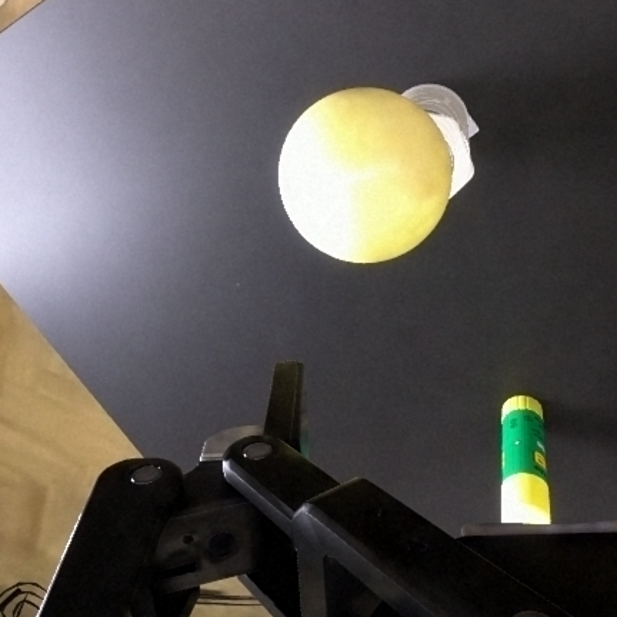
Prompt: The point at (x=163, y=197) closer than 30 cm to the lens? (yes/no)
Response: no

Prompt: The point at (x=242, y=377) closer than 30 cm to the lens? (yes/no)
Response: no

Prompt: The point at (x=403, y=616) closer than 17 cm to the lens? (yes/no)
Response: yes

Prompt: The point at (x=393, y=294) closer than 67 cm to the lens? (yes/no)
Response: yes

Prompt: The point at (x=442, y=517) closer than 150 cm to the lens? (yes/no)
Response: yes

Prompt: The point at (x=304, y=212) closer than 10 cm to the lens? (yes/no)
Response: no

